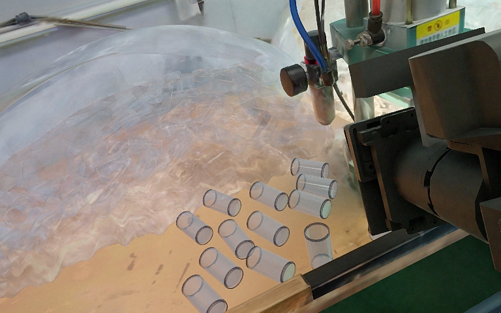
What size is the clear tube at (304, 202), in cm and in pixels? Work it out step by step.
Real size ≈ 6.2 cm
Endpoints: (288, 197), (330, 210)
Apparent size = √((330 − 288)² + (210 − 197)²) = 44 px
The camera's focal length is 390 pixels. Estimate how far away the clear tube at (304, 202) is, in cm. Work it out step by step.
Depth = focal length × real size / apparent size = 390 × 6.2 / 44 = 55.0 cm
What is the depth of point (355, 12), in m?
0.503
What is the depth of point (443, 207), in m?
0.242
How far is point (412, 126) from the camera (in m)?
0.311
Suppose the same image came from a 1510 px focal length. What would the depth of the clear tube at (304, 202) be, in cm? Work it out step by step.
Depth = focal length × real size / apparent size = 1510 × 6.2 / 44 = 212.8 cm
